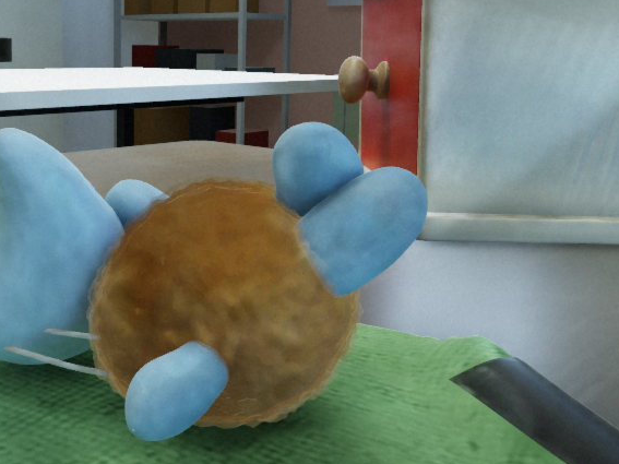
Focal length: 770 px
camera distance difference pixel (x=380, y=59) vs pixel (x=467, y=351) (cm): 20
front-most of the plush toy at (x=180, y=317), pixel (x=151, y=94): plush toy at (x=180, y=317)
3D distance between pixel (x=151, y=94) and the plush toy at (x=180, y=317) (cm): 88
measured depth of pixel (x=82, y=326) (cm): 14
pixel (x=574, y=365) farther than pixel (x=405, y=440) by (cm): 5
estimated depth of pixel (x=48, y=167) (cm): 12
